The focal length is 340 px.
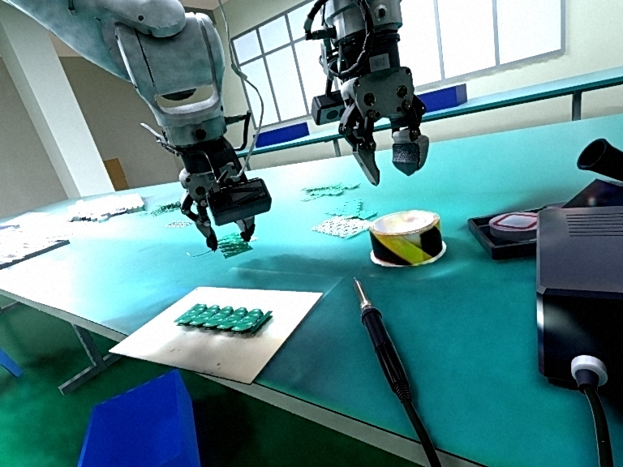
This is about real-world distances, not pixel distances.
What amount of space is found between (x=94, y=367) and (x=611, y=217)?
205.6 centimetres

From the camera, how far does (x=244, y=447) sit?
1112 mm

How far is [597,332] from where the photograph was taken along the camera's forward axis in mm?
189

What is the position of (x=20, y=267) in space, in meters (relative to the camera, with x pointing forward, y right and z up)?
(0.902, -0.769, -0.091)

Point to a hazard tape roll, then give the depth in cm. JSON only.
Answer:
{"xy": [403, 247], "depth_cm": 40.1}

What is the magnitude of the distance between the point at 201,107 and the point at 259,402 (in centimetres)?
116.9

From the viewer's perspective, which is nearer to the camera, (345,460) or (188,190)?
(188,190)

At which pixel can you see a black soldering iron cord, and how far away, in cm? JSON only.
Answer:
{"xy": [600, 436], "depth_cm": 16.2}

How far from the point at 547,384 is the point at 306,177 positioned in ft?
3.456

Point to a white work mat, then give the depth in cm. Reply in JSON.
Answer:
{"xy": [193, 345], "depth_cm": 35.0}

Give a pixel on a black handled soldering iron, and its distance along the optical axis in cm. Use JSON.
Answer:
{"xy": [387, 346], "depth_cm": 26.0}

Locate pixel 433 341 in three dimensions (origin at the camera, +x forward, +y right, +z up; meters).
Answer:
(0.276, 0.099, -0.088)

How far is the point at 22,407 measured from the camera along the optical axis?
159.7 centimetres

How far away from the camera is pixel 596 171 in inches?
14.45

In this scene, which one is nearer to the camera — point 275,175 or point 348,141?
point 348,141

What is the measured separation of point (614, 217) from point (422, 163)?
18.0 centimetres

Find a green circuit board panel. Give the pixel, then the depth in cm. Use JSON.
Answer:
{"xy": [240, 245], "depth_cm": 48.3}

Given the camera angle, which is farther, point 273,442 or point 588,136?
point 273,442

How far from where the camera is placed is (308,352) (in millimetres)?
301

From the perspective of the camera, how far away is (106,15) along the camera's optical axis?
0.342 metres

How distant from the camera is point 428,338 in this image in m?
0.281

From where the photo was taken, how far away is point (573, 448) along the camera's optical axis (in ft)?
0.582
